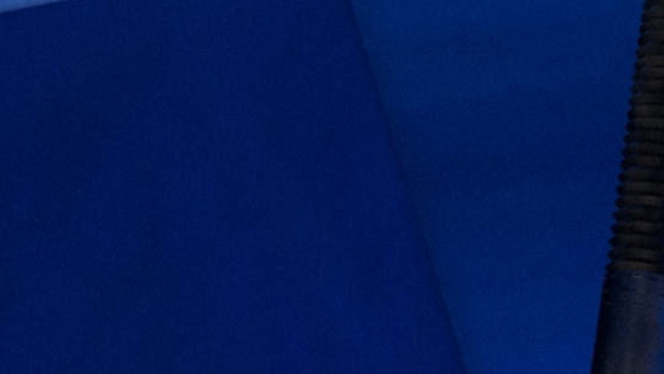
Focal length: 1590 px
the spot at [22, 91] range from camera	11.3 centimeters
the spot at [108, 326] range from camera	11.9 centimeters
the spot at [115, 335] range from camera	12.0 centimeters
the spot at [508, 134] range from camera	17.9 centimeters
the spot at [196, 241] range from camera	13.4 centimeters
